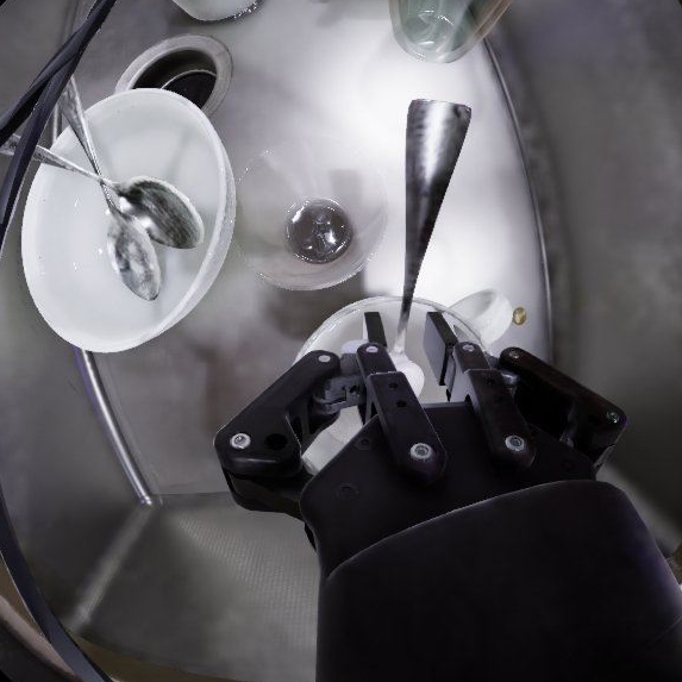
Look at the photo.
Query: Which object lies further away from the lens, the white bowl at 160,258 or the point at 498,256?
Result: The point at 498,256 is the farther one.
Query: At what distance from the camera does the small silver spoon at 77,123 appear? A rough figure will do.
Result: The camera is 13 centimeters from the small silver spoon at 77,123.
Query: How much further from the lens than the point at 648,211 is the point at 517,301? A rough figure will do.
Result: by 11 centimeters
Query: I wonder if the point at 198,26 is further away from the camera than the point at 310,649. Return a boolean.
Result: True
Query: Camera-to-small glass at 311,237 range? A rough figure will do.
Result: Its depth is about 21 centimeters.
